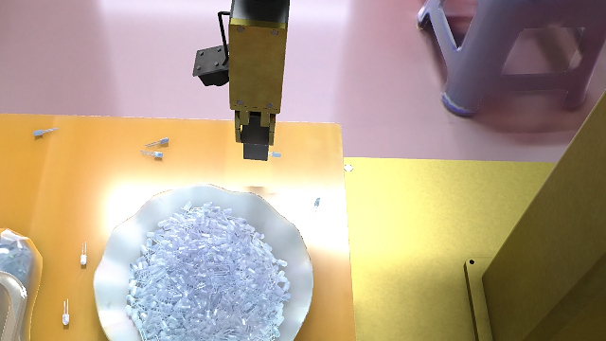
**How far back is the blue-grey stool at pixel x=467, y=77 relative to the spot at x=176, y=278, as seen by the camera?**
Approximately 76.1 cm.

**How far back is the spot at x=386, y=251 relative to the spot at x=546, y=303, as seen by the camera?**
Approximately 22.0 cm.

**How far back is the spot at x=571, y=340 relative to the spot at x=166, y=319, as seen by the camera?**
Approximately 13.1 cm.

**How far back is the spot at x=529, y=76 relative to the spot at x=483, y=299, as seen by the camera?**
Approximately 49.7 cm.

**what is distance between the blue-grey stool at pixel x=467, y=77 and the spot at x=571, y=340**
Approximately 73.6 cm.

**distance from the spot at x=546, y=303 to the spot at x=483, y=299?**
Close to 18.2 cm.

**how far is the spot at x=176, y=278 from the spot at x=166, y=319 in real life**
About 3.6 cm.

